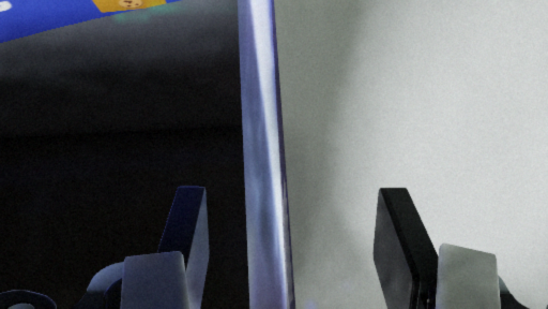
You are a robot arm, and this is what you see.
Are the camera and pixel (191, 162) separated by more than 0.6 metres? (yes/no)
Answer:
no
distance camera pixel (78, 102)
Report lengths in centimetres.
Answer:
32.8 centimetres
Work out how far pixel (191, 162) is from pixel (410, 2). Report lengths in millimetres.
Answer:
193 millimetres
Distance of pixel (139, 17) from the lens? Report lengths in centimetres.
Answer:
24.0 centimetres
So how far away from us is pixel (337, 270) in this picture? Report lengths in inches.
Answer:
14.3 inches
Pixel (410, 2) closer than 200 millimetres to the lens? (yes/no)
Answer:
no
